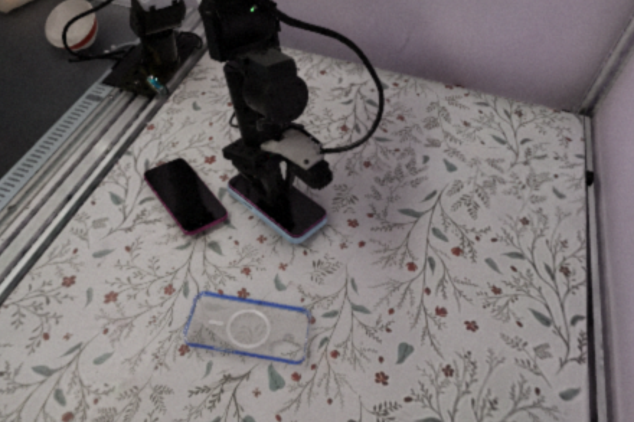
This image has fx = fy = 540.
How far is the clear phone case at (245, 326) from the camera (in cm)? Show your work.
Physical size: about 15.0 cm
Opposite edges: (188, 316), (308, 337)
Size in the image = sqrt((308 - 188)^2 + (337 - 316)^2) = 122 px
Depth = focal length * physical size / size in the image = 540 * 15.0 / 122 = 66.4 cm
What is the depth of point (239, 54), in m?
0.633
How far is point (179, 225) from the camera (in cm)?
75.8
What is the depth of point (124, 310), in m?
0.680
